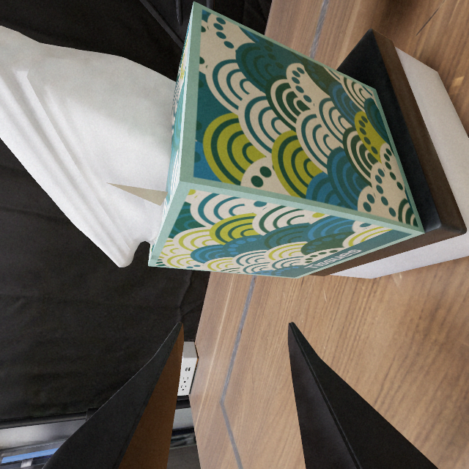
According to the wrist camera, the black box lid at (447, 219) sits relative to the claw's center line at 0.060 m up.
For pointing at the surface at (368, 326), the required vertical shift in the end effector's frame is down.
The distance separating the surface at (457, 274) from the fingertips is 0.173 m.
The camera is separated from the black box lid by 0.129 m.
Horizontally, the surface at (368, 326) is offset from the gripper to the right.
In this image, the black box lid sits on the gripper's right.
